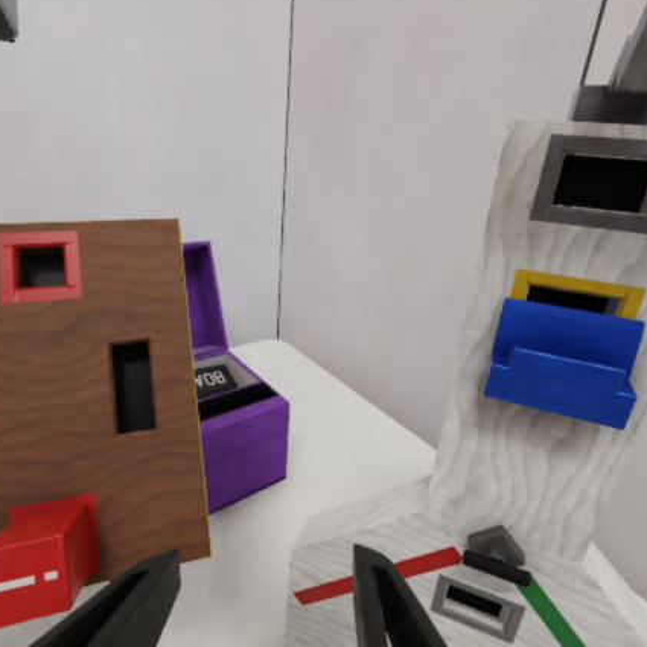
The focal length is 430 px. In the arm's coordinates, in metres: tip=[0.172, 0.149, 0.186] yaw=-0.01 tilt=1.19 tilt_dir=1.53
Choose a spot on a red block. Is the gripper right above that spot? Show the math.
Red block: at (14, 567)
Going straight down, the gripper lands: below the image
Error right in the image ≈ -0.071 m
Error up in the image ≈ 0.016 m
Image right, in the arm's axes = (cos(yaw), sin(yaw)) = (cos(-0.01), sin(-0.01)) = (1.000, -0.010)
Image up, in the arm's axes = (-sin(yaw), cos(yaw)) = (0.010, 1.000)
Move = error right · image right + error up · image up = -0.071 · (1.000, -0.010) + 0.016 · (0.010, 1.000) = (-0.071, 0.017) m
Goal = tip + move = (0.172, 0.149) + (-0.071, 0.017) = (0.101, 0.166) m
Length of the move = √((-0.071)² + 0.017²) = 0.073 m
Lined up (within 0.02 m)? 0.073 ≥ 0.02, so no
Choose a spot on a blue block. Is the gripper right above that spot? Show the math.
Blue block: at (559, 369)
Going straight down, the gripper lands: below the image
Error right in the image ≈ 0.082 m
Error up in the image ≈ 0.047 m
Image right, in the arm's axes = (cos(yaw), sin(yaw)) = (cos(-0.01), sin(-0.01)) = (1.000, -0.010)
Image up, in the arm's axes = (-sin(yaw), cos(yaw)) = (0.010, 1.000)
Move = error right · image right + error up · image up = 0.082 · (1.000, -0.010) + 0.047 · (0.010, 1.000) = (0.082, 0.046) m
Goal = tip + move = (0.172, 0.149) + (0.082, 0.046) = (0.254, 0.195) m
Length of the move = √(0.082² + 0.046²) = 0.094 m
Lined up (within 0.02 m)? 0.094 ≥ 0.02, so no
